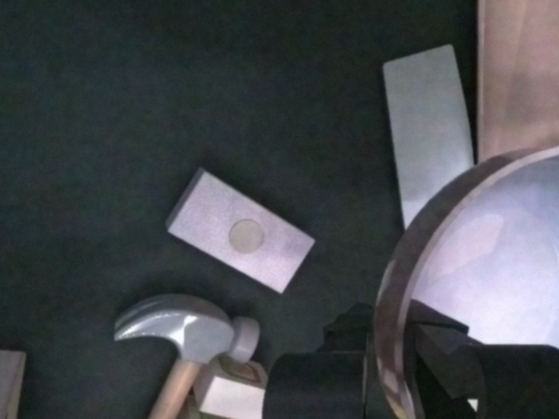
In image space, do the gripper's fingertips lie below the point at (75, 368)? No
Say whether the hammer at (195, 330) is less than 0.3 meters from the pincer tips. Yes
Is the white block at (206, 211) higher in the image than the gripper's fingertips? Yes
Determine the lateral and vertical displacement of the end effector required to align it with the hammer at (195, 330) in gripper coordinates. Left 0.088 meters, down 0.044 meters
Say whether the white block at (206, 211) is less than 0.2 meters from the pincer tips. Yes
